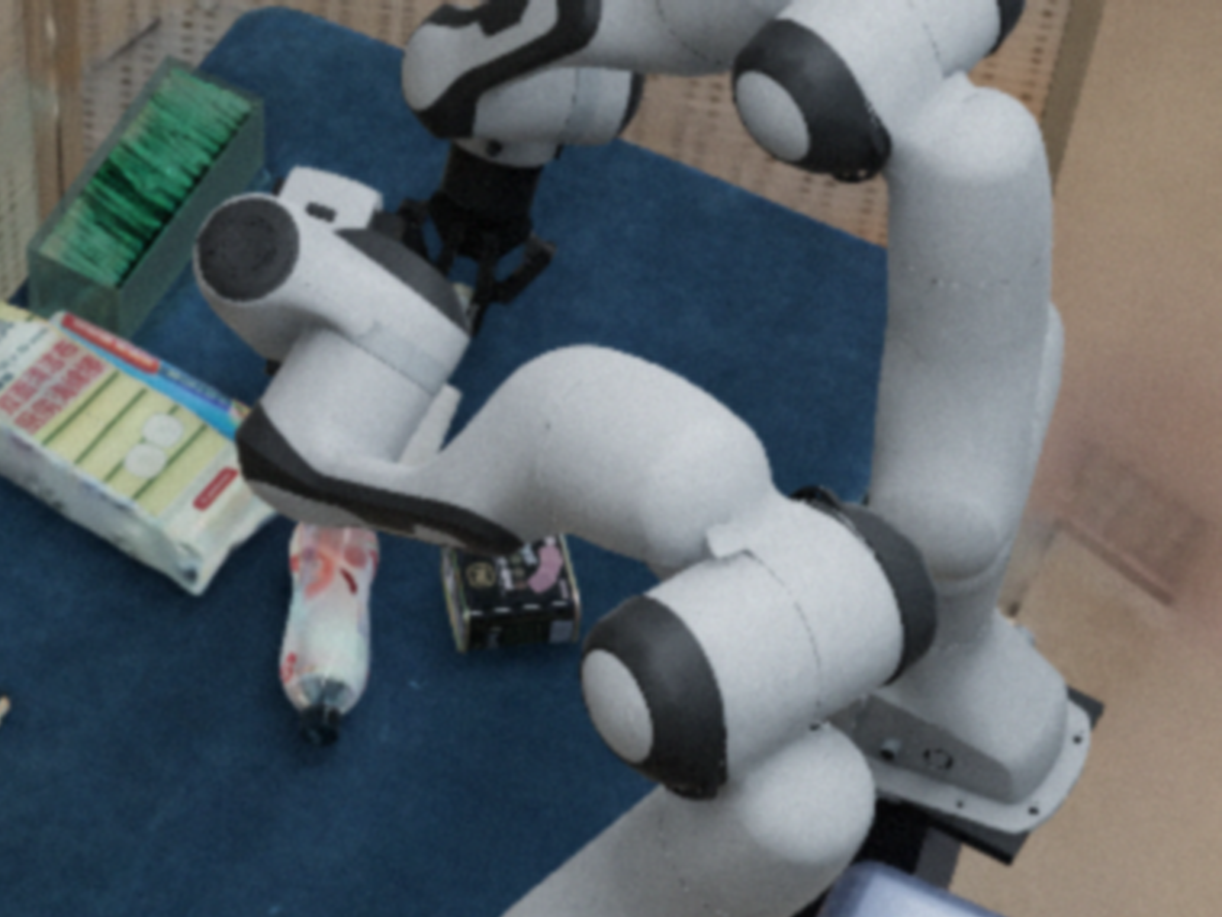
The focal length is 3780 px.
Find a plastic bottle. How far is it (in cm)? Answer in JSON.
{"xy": [323, 657], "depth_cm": 287.7}
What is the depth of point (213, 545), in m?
2.955
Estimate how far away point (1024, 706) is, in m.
2.857
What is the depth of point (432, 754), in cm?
290.5
